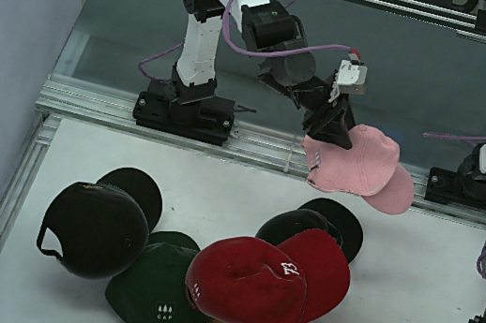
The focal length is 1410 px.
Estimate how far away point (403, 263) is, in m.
2.720
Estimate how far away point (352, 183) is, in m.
2.450
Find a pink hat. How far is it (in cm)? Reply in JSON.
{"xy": [343, 167], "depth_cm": 244.8}
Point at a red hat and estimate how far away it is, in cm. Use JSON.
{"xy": [304, 288], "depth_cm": 237.3}
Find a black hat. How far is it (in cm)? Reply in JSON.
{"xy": [87, 236], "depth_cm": 241.3}
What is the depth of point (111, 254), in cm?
242.9
